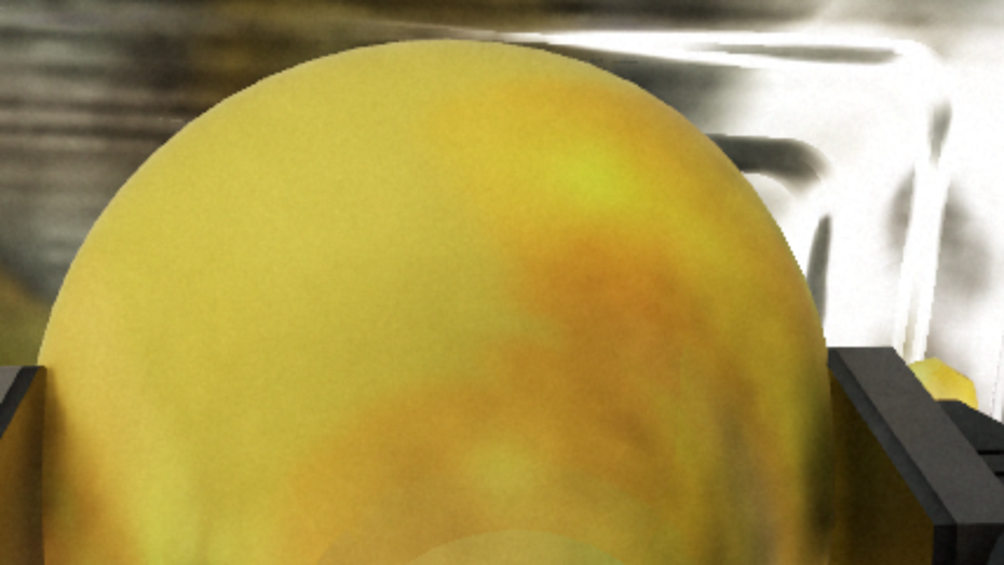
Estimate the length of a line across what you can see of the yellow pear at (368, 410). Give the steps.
Actual size ≈ 6.4 cm
Edge pixels: (44, 410), (832, 410)
Apparent size = 832 - 44 = 788 px
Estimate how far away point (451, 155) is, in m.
0.132
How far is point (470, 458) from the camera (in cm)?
10.3
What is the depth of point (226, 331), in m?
0.126
